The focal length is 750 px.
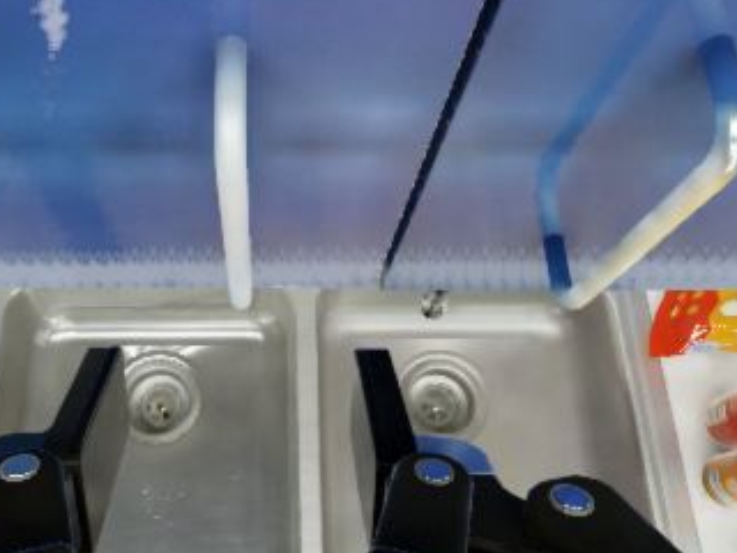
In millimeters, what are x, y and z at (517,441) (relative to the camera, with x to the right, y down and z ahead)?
(185, 213, 1011)

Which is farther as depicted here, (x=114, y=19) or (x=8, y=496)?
(x=114, y=19)

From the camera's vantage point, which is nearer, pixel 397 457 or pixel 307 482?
pixel 397 457

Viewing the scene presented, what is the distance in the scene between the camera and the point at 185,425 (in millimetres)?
960

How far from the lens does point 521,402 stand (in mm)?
1031

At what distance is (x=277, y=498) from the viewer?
925mm

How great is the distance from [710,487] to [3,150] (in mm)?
860

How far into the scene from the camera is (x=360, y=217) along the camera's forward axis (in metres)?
0.246

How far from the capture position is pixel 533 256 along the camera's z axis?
286mm

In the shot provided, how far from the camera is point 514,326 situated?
3.492ft

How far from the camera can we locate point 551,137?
209 millimetres

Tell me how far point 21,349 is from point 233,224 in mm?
842

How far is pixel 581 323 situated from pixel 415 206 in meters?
0.839

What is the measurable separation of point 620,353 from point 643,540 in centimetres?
88.4

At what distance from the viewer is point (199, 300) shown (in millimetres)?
961

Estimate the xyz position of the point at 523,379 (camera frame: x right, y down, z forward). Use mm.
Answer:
(201, 136, 1043)

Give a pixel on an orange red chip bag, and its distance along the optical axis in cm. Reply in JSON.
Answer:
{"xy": [680, 312], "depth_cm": 95.8}
